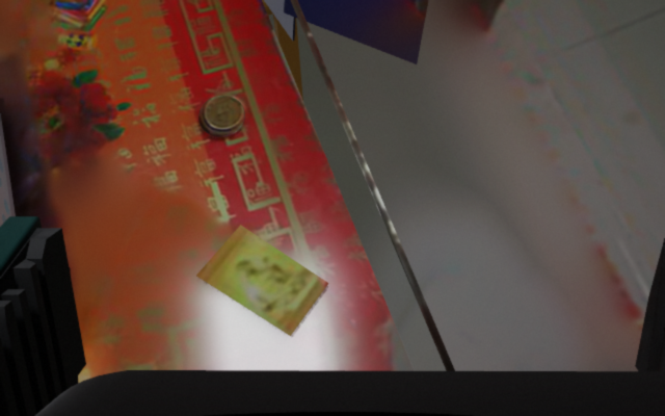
Report the depth value at the small yellow rectangle at pixel (242, 259).
I'd say 379 millimeters.

How far off is the small yellow rectangle at pixel (242, 259) from the point at (219, 405)?
Just about 364 millimeters.

If I'm looking through this camera, how far away is the small round disc at pixel (219, 109)?
Approximately 409 millimeters.

The point at (420, 31) or the point at (35, 357): which one is nearer the camera?
The point at (35, 357) sits closer.

